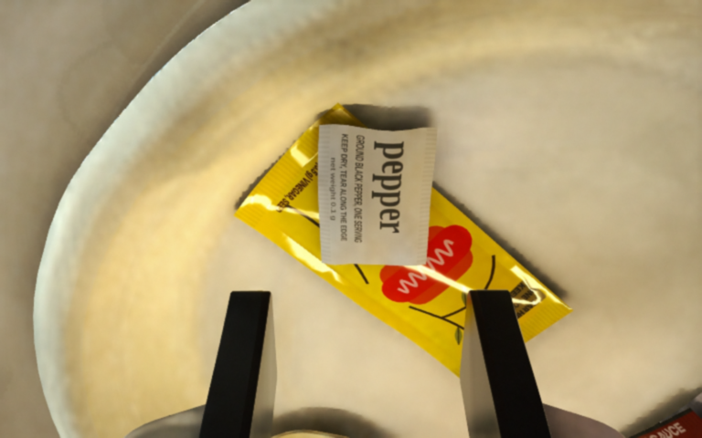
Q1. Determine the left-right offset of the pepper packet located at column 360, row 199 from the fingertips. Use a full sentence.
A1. The off-center distance of the pepper packet located at column 360, row 199 from the gripper centerline is 0.1 cm left.

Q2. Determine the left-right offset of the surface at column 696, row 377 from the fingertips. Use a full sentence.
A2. The off-center distance of the surface at column 696, row 377 from the gripper centerline is 8.9 cm right.

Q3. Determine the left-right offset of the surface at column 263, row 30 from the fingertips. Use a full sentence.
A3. The off-center distance of the surface at column 263, row 30 from the gripper centerline is 1.8 cm left.

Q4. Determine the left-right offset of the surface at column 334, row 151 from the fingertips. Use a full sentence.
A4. The off-center distance of the surface at column 334, row 151 from the gripper centerline is 0.7 cm left.

